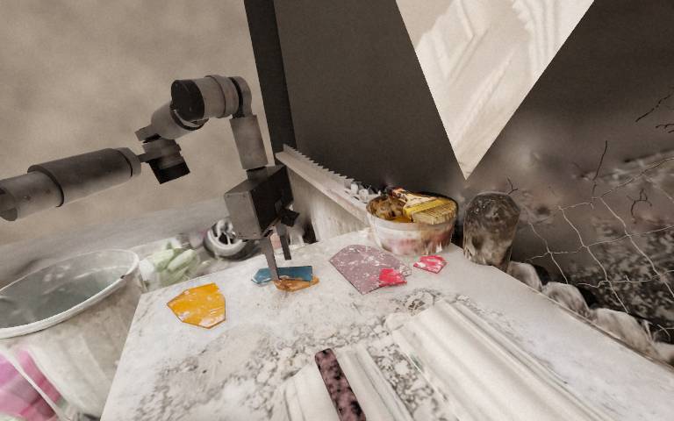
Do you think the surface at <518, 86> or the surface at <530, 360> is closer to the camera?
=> the surface at <530, 360>
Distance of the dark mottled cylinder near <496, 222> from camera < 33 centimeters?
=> no
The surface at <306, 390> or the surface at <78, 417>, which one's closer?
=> the surface at <306, 390>
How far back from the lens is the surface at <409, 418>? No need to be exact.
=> approx. 31 centimeters
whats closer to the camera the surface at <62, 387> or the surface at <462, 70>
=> the surface at <462, 70>
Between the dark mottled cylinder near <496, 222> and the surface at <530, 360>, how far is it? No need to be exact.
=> approx. 23 centimeters
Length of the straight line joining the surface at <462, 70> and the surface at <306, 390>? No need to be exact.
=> approx. 51 centimeters
